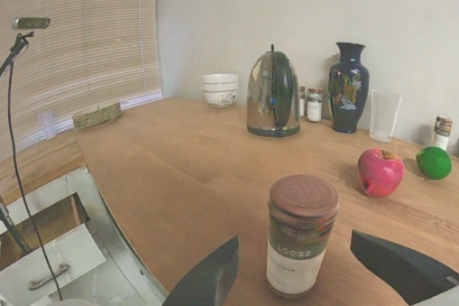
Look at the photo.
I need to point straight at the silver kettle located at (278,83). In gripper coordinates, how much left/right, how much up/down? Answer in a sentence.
Go 0.6 inches right and 8.5 inches up.
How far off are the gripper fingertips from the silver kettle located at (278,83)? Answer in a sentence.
It's 14.3 inches.
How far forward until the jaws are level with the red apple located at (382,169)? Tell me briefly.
Roughly 4.7 inches ahead of the tips.
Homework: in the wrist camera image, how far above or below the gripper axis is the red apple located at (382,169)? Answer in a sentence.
Moving 1.9 inches up aligns it.
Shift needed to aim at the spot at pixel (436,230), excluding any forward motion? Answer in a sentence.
It needs 9.0 inches right and 1.5 inches down.
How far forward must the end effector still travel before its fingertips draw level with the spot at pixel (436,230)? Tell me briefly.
Looks like 3.0 inches.
